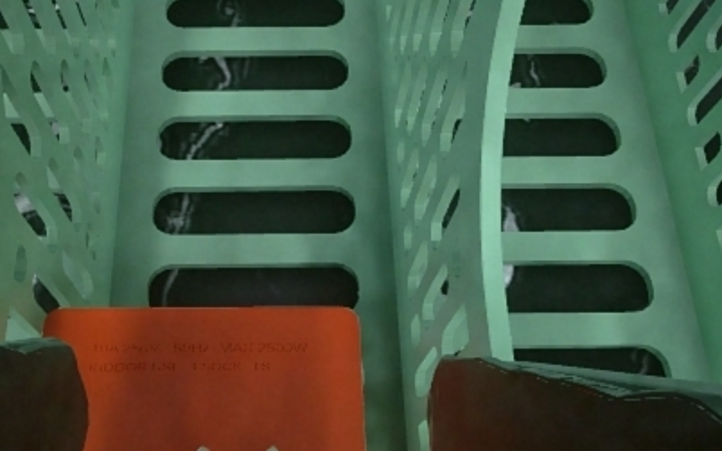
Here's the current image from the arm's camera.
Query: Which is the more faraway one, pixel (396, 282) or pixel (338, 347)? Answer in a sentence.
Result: That's pixel (396, 282).
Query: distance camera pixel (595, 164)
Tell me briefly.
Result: Around 0.231 metres.
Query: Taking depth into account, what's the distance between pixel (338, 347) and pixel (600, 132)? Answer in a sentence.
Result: It comes to 0.136 metres.
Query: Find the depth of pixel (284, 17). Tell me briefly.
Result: 0.249 metres from the camera.
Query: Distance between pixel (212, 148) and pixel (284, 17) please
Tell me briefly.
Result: roughly 0.054 metres
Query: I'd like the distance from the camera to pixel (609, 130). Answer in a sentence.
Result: It's about 0.243 metres away.
